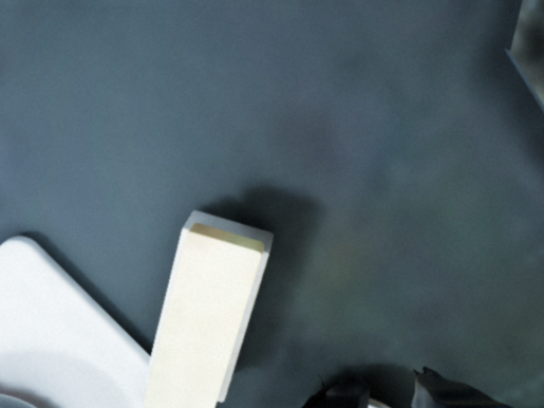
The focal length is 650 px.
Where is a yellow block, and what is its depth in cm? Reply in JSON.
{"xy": [204, 277], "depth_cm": 22.8}
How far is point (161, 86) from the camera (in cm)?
23.4
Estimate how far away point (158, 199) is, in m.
0.250
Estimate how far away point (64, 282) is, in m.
0.256
